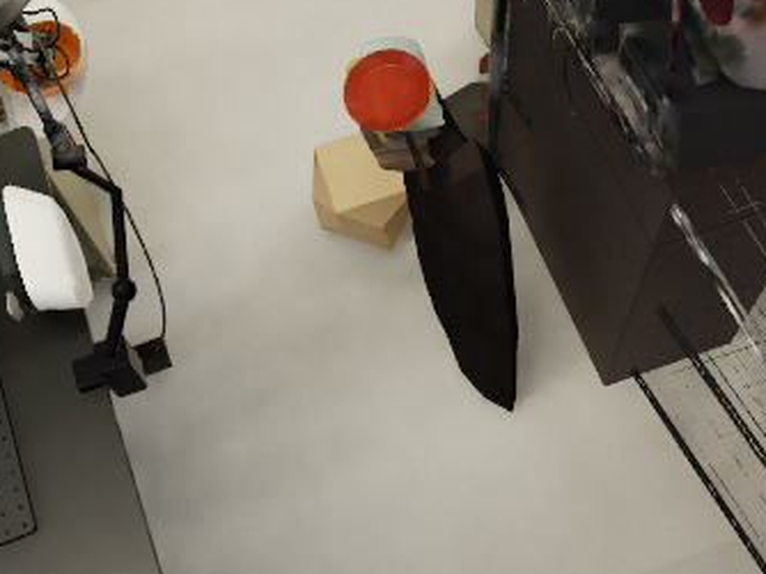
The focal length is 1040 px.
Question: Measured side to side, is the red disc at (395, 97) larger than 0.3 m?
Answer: No

